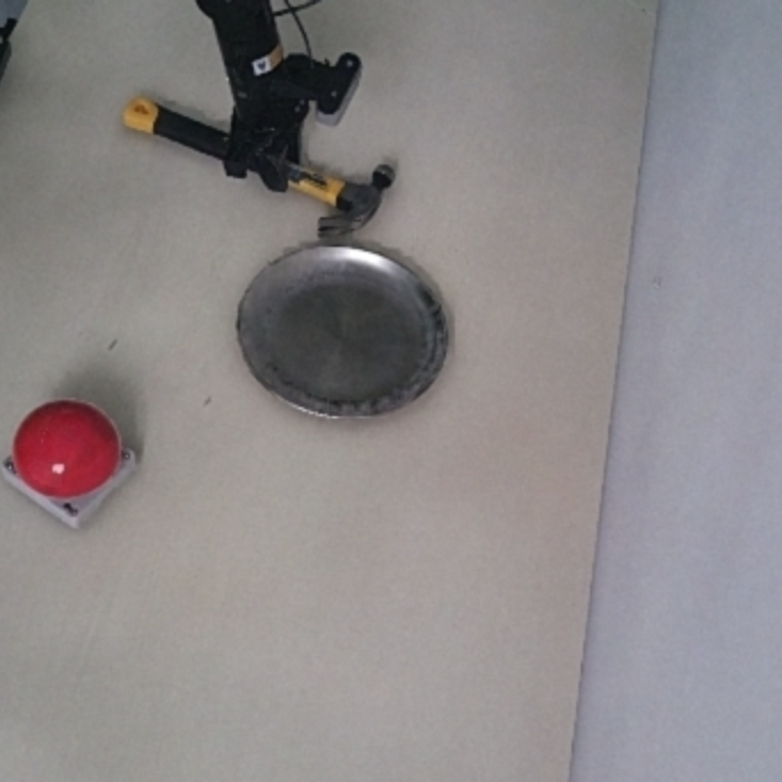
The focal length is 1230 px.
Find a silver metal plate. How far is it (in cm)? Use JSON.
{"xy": [316, 307], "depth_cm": 119.8}
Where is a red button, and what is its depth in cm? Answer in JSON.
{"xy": [56, 463], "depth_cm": 100.1}
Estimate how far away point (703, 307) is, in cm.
92.3
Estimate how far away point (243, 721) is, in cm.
98.4
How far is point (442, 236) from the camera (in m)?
1.26
